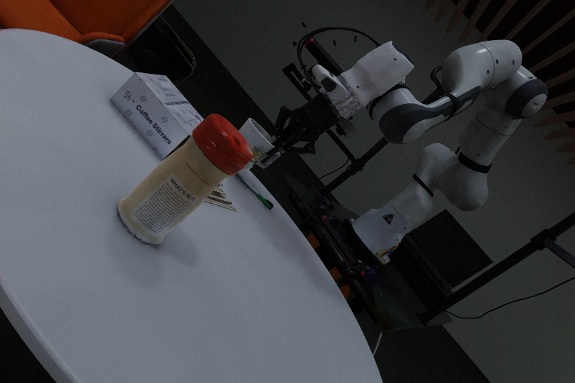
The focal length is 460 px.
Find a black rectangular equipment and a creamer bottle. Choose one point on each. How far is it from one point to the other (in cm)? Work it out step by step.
Black rectangular equipment: pixel (441, 256), depth ≈ 222.0 cm
Creamer bottle: pixel (145, 216), depth ≈ 55.9 cm
Gap across the image ≈ 106.9 cm
Depth gap = 222.0 - 55.9 = 166.1 cm
Total distance = √(gap across the image² + depth gap²) = √(106.9² + 166.1²) = 197.5 cm
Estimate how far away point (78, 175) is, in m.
0.563
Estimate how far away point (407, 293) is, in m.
1.785
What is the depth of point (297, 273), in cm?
96.1
